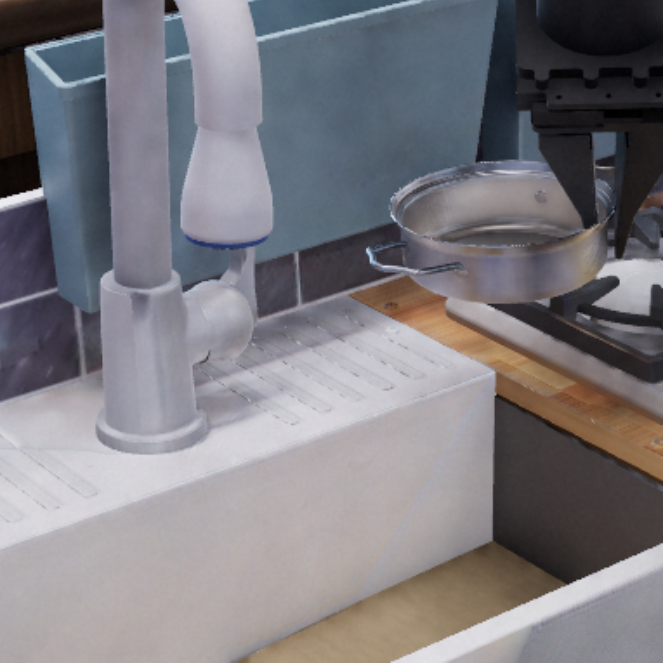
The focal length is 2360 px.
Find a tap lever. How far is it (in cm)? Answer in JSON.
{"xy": [226, 342], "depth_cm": 105.0}
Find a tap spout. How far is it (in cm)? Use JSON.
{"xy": [235, 170], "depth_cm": 88.8}
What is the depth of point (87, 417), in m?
1.074
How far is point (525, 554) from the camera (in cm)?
111.9
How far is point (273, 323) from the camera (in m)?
1.162
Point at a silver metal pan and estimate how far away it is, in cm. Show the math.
Location: (485, 231)
Edge pixels: (401, 231), (607, 231)
Apparent size = 607 − 401 = 206 px
Physical size ≈ 8.8 cm
Depth = focal length × physical size ÷ apparent size = 2360 × 8.8 ÷ 206 = 100.8 cm
